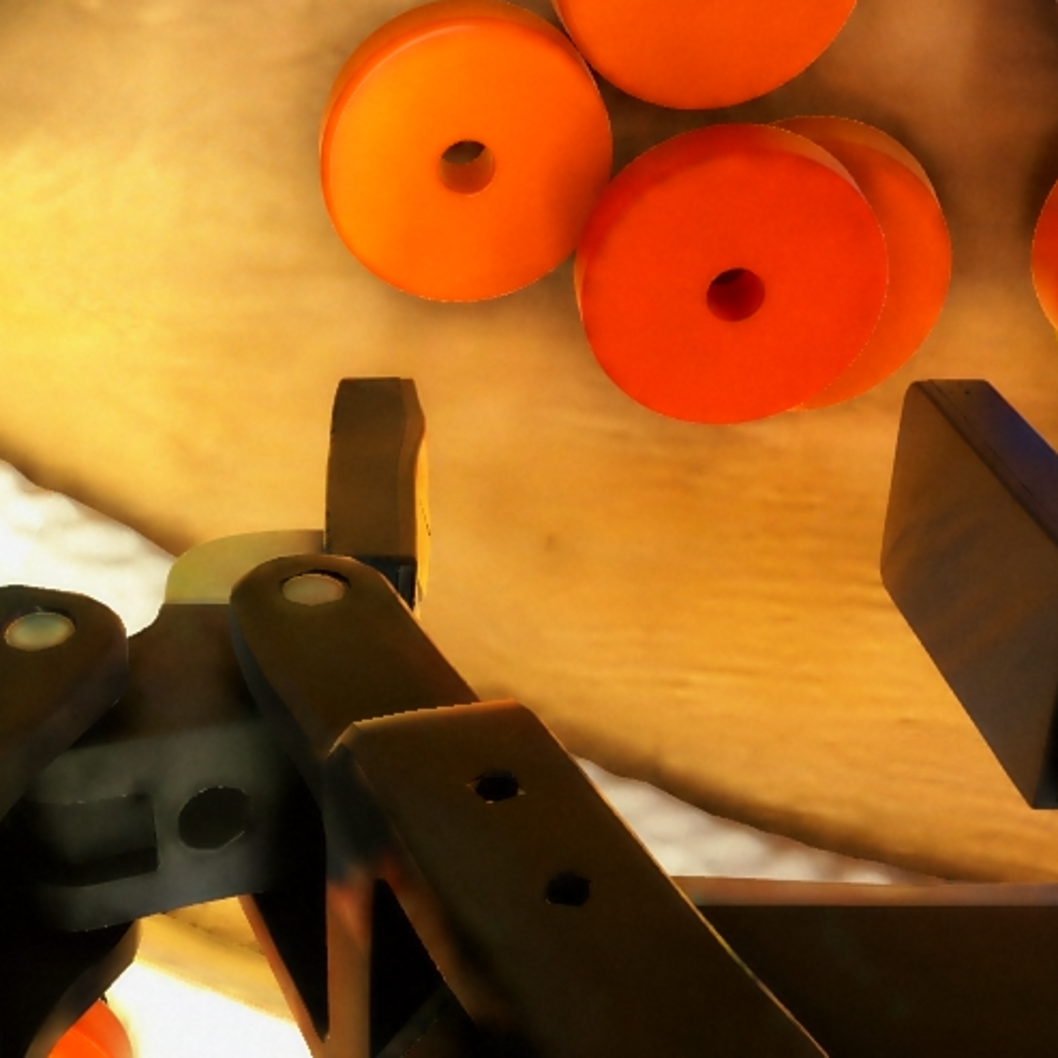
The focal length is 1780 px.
**Question:** What width must the gripper clear to close on the red ring at pixel (787, 345)? Measure in centimetres.
**Answer:** About 3.7cm

**Question:** What's the distance from my viewpoint to the red ring at pixel (787, 345)? Measure in centimetres.
**Answer:** About 21.8cm

